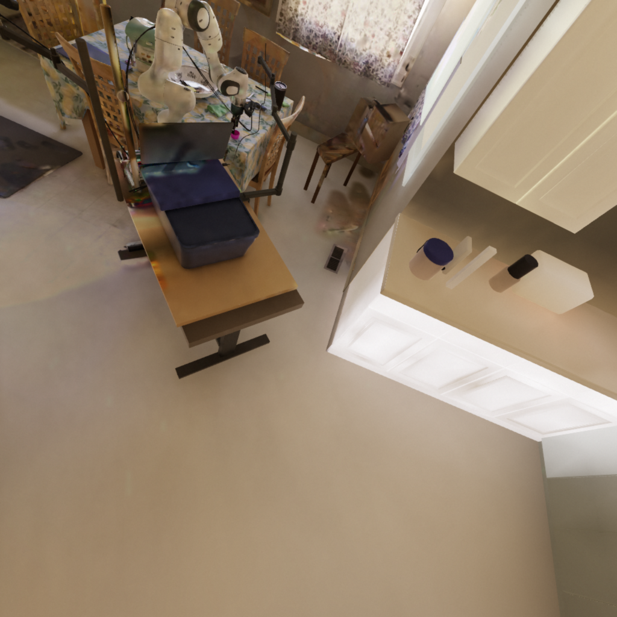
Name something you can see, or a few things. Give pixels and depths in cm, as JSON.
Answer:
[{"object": "dark rectangular panel", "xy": [192, 151], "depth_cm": 142.5}, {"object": "chair", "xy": [261, 175], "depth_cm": 234.5}, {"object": "tub", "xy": [208, 236], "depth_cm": 136.8}]

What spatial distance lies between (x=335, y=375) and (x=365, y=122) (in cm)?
220.5

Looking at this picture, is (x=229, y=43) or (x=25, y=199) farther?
(x=229, y=43)

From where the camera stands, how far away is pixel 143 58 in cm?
202.9

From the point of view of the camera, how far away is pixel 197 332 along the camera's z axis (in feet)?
4.49

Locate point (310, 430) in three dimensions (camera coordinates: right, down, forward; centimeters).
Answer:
(1.0, 78.9, 202.3)

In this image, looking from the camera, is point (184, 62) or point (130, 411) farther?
point (184, 62)

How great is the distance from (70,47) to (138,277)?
130.2cm

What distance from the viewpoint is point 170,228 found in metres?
1.37

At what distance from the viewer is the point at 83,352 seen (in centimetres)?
185.5

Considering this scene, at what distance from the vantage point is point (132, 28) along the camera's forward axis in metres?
1.93

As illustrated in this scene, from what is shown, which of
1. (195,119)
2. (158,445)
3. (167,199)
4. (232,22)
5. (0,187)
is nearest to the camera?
(167,199)

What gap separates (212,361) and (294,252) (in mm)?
1206

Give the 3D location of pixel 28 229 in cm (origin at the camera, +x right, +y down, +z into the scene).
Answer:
(-190.7, -53.9, 212.8)

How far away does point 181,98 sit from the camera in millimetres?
1454

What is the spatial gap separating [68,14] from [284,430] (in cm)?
322.3

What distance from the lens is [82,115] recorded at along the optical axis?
215.7 centimetres

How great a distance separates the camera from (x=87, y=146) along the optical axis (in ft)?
8.64
